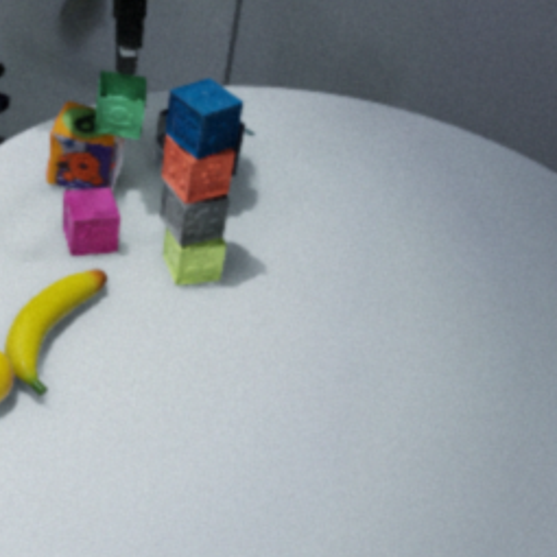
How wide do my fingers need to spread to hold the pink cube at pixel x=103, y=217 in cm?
About 6.7 centimetres
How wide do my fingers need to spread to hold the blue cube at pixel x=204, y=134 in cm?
About 7.6 centimetres
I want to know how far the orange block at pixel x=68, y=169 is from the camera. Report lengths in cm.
About 114.3 centimetres
